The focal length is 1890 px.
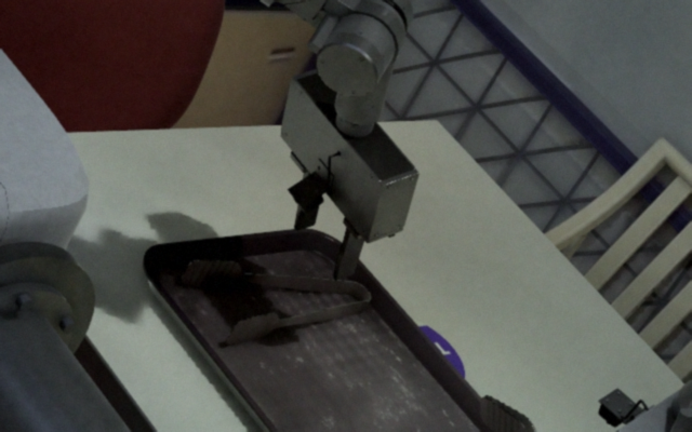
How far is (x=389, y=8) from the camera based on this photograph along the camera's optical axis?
171.2cm

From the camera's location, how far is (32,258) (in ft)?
4.01

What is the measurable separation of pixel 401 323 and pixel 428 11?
1037 mm

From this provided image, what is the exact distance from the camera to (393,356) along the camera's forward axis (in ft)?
6.71

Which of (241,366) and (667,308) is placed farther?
(667,308)

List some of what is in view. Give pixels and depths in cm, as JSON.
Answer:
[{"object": "cream slatted chair", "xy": [638, 230], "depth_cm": 270.9}]

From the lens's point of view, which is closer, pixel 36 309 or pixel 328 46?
pixel 36 309

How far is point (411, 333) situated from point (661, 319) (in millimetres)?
704

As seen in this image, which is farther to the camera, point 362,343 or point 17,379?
point 362,343

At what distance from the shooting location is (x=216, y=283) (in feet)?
6.50

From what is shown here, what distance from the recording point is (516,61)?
9.430ft

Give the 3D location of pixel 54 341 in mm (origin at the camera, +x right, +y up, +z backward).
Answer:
(-190, -82, -1235)

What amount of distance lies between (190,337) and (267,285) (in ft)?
0.55

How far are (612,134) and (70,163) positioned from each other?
160.8cm

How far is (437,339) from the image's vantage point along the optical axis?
2119 millimetres

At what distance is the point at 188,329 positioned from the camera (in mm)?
1891

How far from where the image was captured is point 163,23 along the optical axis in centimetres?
256.5

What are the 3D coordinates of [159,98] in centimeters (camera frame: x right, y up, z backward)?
(-25.8, 16.3, -262.6)
